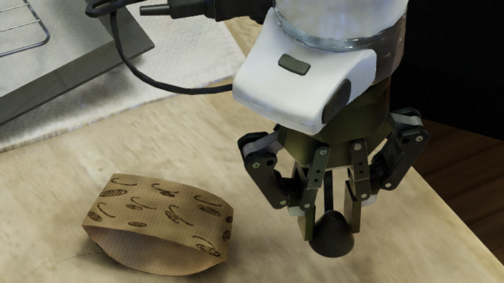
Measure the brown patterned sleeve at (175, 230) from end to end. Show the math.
Physical span ≈ 11.1 cm
Endpoints: (88, 212), (229, 241)
Apparent span = √((229 − 88)² + (241 − 212)²) = 144 px
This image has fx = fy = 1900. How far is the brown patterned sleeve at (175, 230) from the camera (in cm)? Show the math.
Depth = focal length × physical span / apparent span = 1900 × 11.1 / 144 = 146.5 cm
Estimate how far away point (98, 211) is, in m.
1.459
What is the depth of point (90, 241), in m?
1.489
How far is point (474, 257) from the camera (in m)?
1.483
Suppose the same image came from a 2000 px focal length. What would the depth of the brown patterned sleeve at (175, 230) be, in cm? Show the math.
Depth = focal length × physical span / apparent span = 2000 × 11.1 / 144 = 154.2 cm
